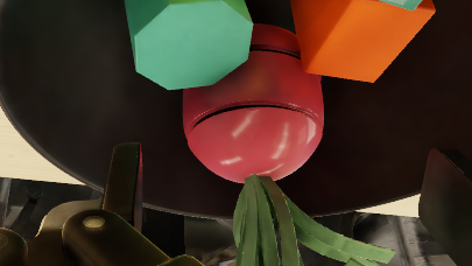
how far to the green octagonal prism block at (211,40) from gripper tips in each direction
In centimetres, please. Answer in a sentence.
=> In the tool frame, the green octagonal prism block at (211,40) is offset from the fingertips by 1.7 centimetres left, 3.0 centimetres up and 2.5 centimetres forward.
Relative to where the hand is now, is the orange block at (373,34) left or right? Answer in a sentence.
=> Relative to the end effector, the orange block at (373,34) falls on the right.
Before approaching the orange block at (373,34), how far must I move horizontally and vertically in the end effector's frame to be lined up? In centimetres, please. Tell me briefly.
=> Go 3.4 centimetres right and 3.1 centimetres up.
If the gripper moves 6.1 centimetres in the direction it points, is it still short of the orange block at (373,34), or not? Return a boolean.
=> false
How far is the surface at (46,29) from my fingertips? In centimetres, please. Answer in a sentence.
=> Distance from the claw tips to the surface at (46,29) is estimated at 8.3 centimetres.
